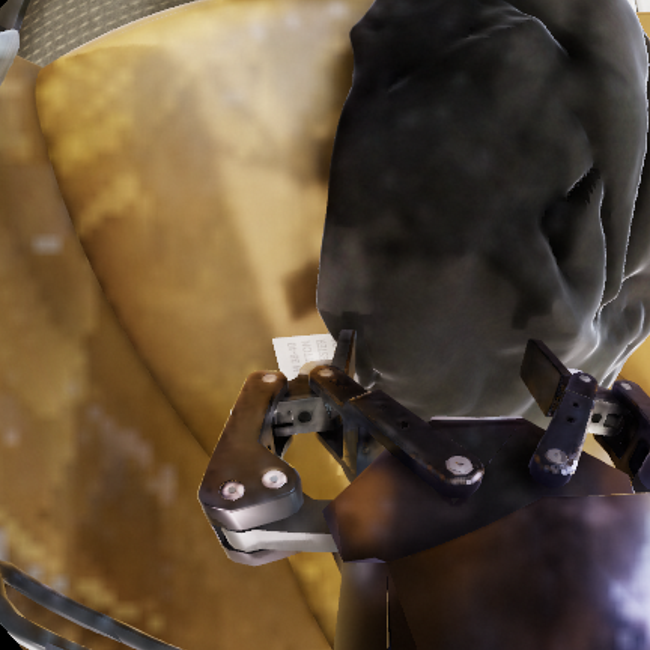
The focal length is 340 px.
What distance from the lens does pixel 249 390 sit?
0.338 ft

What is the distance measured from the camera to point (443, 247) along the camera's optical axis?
5.74 inches

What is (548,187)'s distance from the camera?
133 mm

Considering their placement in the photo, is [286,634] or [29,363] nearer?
[29,363]

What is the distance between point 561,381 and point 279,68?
0.229m

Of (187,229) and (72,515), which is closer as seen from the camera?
(72,515)

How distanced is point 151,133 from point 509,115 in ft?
0.660

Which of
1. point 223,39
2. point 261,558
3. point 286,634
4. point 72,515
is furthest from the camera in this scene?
point 286,634

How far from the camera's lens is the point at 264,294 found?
0.753ft

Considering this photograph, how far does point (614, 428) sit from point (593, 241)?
0.337 ft

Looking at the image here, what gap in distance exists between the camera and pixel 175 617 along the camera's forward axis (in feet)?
0.364

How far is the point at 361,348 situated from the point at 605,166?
169 mm

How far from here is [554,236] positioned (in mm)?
145

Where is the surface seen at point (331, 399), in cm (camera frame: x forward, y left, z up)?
(9.9, -0.2, -2.2)

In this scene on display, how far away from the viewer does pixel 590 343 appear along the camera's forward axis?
0.168 m

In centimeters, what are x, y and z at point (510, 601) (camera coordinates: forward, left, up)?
(2.5, -2.0, -3.2)

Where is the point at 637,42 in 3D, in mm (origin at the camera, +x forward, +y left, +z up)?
(77, -168, 164)

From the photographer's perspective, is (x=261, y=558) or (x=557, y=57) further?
(x=557, y=57)

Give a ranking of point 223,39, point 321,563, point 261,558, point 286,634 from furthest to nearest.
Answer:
1. point 321,563
2. point 286,634
3. point 223,39
4. point 261,558

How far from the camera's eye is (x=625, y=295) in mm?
194

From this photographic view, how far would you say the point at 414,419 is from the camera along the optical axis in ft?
0.268

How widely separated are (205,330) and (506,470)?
0.209 m

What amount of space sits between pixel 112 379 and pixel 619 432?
0.259m
